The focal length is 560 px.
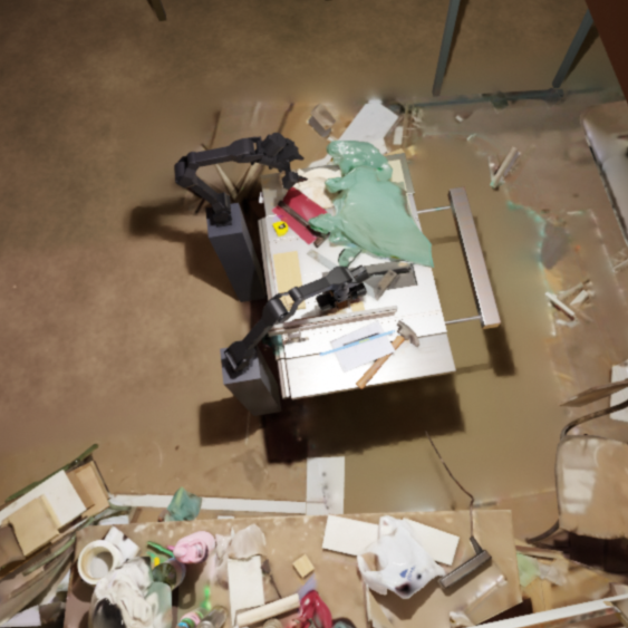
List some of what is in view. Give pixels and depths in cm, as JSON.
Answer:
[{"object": "white rectangular panel", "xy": [247, 580], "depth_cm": 188.3}, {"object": "crumpled off-white cloth", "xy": [112, 596], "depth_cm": 170.8}, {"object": "white plastic bag", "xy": [397, 560], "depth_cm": 180.7}, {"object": "masking tape roll", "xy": [95, 548], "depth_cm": 186.8}, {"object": "green plastic bag", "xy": [382, 182], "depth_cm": 210.9}]

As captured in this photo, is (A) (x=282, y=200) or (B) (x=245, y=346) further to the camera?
(A) (x=282, y=200)

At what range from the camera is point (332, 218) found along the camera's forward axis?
210.4 centimetres

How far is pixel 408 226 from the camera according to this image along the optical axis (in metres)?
2.169

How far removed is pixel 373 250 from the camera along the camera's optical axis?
2.176 meters

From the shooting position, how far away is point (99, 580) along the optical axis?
69.11 inches

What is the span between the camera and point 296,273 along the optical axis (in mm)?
2211

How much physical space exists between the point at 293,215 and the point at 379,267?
41.2cm

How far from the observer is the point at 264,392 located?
7.659ft

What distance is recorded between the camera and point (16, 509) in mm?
2317

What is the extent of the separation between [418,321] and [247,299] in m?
1.154

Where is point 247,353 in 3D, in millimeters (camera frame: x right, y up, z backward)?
(-235, -137, -1976)

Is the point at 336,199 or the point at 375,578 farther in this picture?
the point at 336,199

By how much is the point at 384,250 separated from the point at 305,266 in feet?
1.056

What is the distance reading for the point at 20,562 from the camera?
235.1 cm

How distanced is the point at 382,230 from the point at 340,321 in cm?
38.3

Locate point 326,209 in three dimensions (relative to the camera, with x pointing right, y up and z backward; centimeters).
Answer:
(5.2, 43.7, -231.9)

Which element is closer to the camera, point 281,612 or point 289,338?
point 281,612
